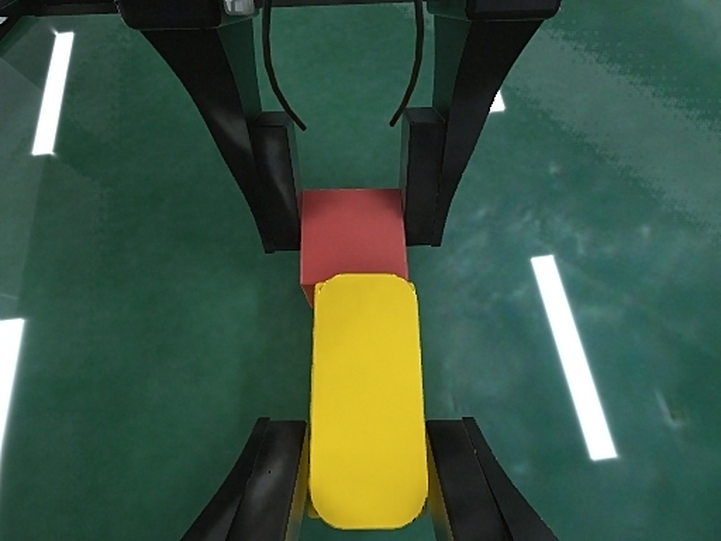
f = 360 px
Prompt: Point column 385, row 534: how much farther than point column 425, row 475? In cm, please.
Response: 4.4 cm

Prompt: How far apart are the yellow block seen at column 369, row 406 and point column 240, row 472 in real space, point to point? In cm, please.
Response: 3.2 cm

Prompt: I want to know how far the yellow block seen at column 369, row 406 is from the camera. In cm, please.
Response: 8.5 cm

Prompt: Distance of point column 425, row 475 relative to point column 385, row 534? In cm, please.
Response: 6.4 cm

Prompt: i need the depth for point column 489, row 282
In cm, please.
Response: 15.5 cm

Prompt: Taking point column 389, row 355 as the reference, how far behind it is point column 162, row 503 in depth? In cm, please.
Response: 3.8 cm

